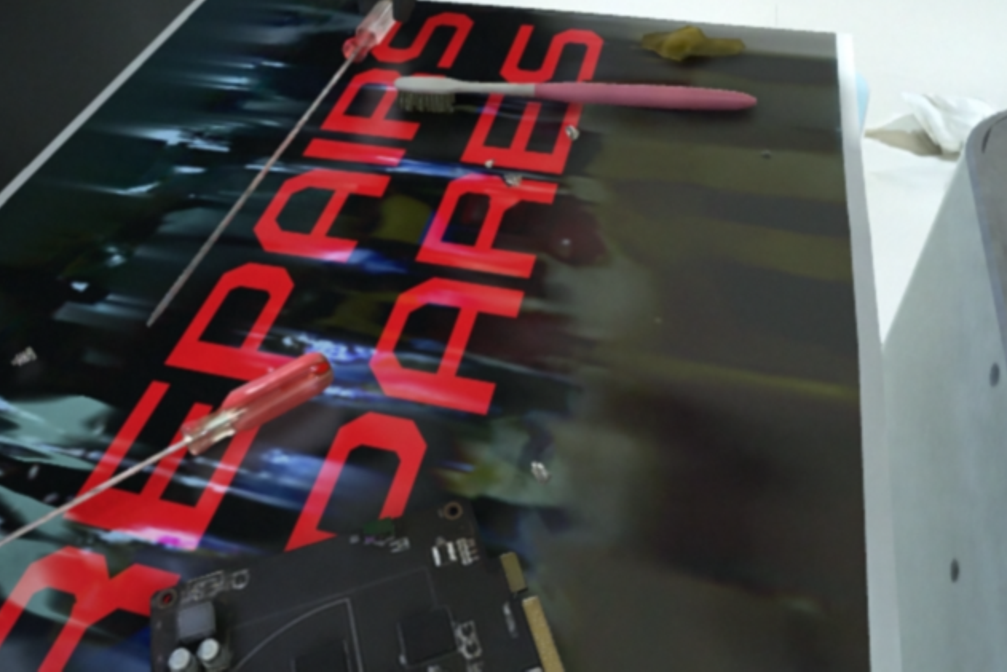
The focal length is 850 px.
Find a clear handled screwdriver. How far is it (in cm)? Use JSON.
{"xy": [374, 32], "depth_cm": 45.8}
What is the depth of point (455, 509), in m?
0.276
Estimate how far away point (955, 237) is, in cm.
38.3
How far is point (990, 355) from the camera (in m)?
0.319
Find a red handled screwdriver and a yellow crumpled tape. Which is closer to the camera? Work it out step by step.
Red handled screwdriver: at (260, 401), depth ≈ 30.1 cm
Yellow crumpled tape: at (666, 47), depth ≈ 46.8 cm
Comparison: 30.1 < 46.8
Answer: red handled screwdriver
